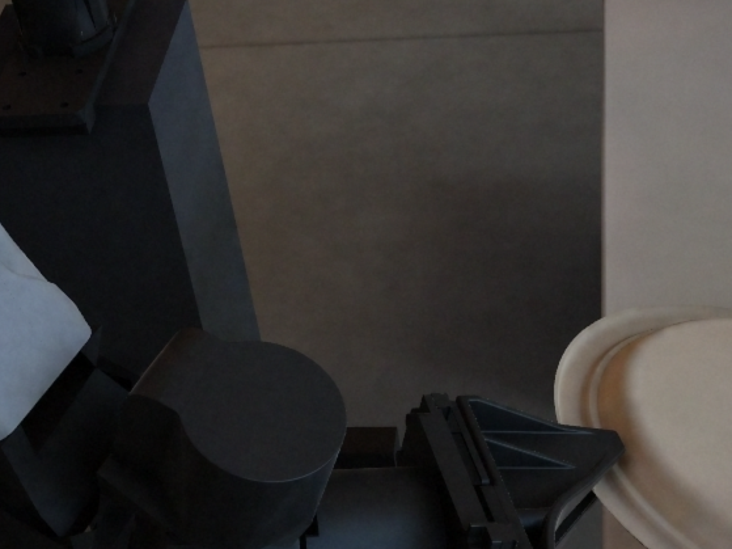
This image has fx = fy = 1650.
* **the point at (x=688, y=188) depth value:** 0.97 m
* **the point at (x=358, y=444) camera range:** 1.71 m
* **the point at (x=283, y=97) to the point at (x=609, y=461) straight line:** 1.83 m
